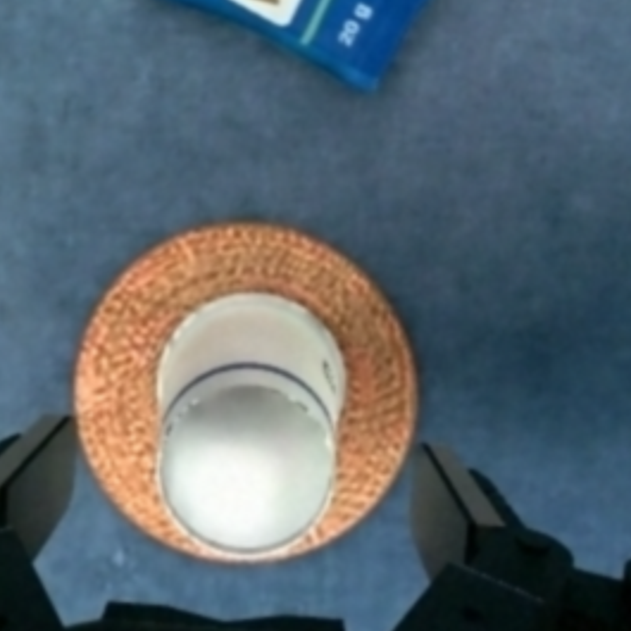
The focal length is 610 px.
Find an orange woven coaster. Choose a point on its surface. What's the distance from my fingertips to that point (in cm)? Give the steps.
Where the fingertips would meet: at (244, 462), depth ≈ 14.5 cm
Orange woven coaster: at (370, 344), depth ≈ 27.5 cm
Forward = object depth - fingertip depth = 27.5 - 14.5 = 13.0 cm
Right of the fingertips ≈ 5.2 cm
Down from the fingertips ≈ -0.4 cm
Straight-line distance = √(forward² + right² + down²) = √(13.0² + 5.2² + (-0.4)²) = 14.0 cm
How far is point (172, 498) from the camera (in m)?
0.19
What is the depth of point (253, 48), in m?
0.27
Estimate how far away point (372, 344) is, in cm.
27.5
